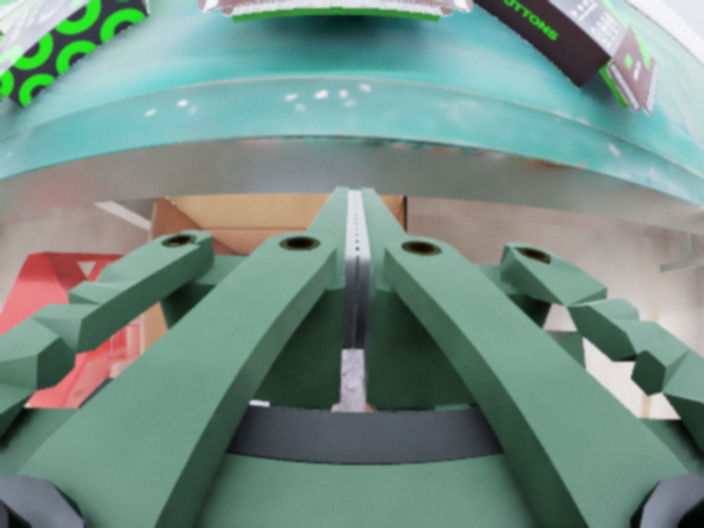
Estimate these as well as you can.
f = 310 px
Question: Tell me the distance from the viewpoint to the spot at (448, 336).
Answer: Approx. 0.03 metres

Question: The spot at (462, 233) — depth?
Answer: Approx. 1.00 metres

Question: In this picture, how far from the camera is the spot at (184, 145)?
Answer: Approx. 0.18 metres

